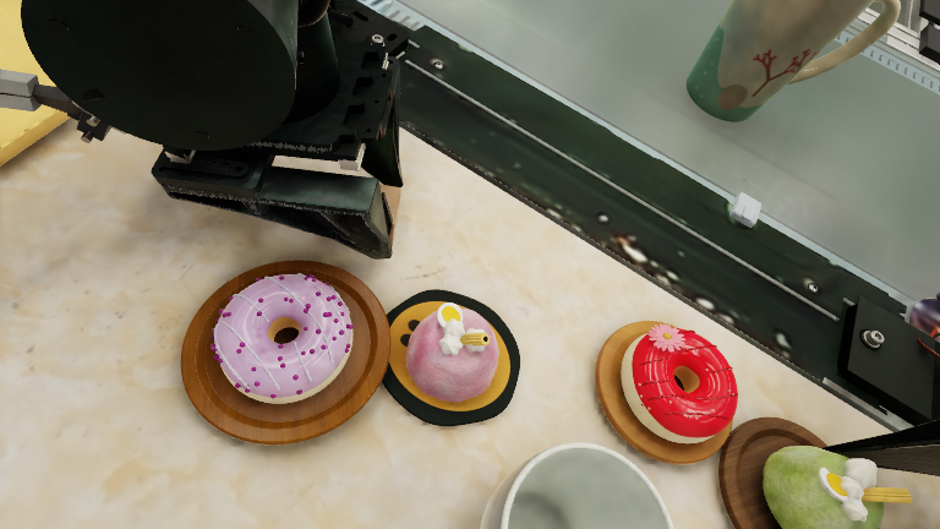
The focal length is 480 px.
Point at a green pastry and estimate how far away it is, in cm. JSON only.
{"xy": [834, 487], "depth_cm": 24.8}
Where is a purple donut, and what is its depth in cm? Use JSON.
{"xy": [266, 372], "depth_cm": 23.4}
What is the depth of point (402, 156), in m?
0.37
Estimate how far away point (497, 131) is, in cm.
39.8
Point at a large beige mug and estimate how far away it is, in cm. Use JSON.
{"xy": [744, 77], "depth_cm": 41.6}
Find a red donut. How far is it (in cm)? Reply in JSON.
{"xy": [655, 371], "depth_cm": 27.7}
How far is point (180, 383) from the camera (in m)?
0.26
